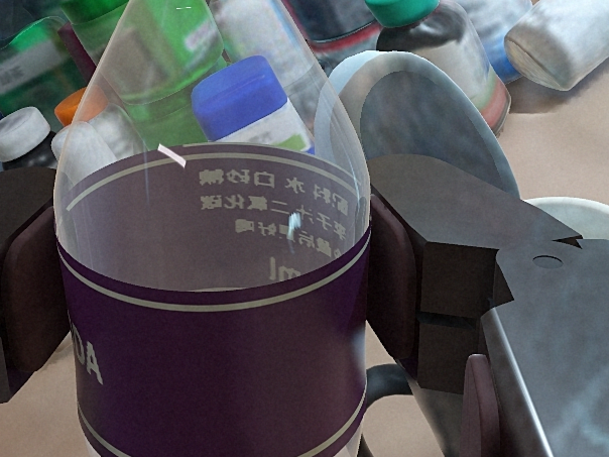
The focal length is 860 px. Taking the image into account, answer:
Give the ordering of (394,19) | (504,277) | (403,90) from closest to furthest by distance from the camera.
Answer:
(504,277) < (403,90) < (394,19)

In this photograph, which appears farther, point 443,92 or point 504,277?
point 443,92

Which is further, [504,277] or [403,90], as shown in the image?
[403,90]

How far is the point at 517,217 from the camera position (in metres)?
0.17

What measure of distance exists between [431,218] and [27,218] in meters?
0.08

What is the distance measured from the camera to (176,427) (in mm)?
169

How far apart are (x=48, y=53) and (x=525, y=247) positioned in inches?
26.16

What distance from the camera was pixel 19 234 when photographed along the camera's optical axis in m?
0.17

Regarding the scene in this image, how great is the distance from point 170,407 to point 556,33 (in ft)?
1.37

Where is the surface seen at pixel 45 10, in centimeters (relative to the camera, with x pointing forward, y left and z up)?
(80.3, 24.9, 21.0)

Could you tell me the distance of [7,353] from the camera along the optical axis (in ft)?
0.55

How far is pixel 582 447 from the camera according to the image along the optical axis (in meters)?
0.11

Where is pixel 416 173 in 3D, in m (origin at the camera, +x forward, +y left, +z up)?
(0.194, -0.025, 0.013)

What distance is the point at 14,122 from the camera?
65.4 cm

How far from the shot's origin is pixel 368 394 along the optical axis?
30.0cm

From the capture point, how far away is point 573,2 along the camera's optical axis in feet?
1.71

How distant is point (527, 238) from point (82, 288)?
0.09 metres
